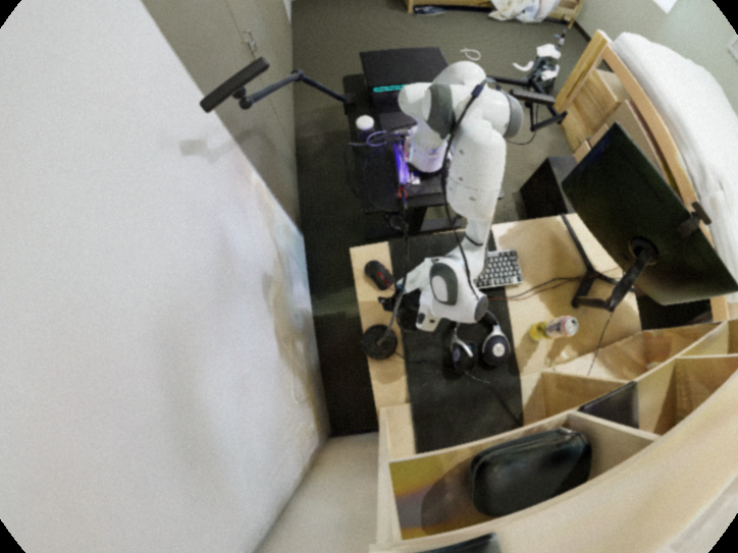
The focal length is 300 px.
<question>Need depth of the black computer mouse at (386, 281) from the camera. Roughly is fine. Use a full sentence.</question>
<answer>The camera sees the black computer mouse at (386, 281) at a depth of 103 centimeters.</answer>
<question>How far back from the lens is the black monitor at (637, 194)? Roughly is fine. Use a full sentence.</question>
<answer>Relative to the camera, the black monitor at (637, 194) sits at a depth of 63 centimeters.</answer>
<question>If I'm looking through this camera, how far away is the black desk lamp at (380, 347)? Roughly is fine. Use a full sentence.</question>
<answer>From the lens, the black desk lamp at (380, 347) is about 99 centimeters away.</answer>
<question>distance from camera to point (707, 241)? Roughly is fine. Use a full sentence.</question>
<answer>In this image, the depth of point (707, 241) is roughly 48 centimeters.</answer>
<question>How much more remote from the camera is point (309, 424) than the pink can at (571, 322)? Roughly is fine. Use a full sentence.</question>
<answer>Taking the pink can at (571, 322) as the reference, point (309, 424) is farther away by 50 centimeters.</answer>
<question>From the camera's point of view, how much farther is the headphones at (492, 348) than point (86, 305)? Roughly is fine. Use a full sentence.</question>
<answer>Subtracting the depth of point (86, 305) from that of the headphones at (492, 348) gives 65 centimeters.</answer>
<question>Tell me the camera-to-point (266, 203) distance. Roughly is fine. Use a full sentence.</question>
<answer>From the lens, point (266, 203) is about 123 centimeters away.</answer>
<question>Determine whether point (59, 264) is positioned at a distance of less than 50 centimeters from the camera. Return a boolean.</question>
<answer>true</answer>
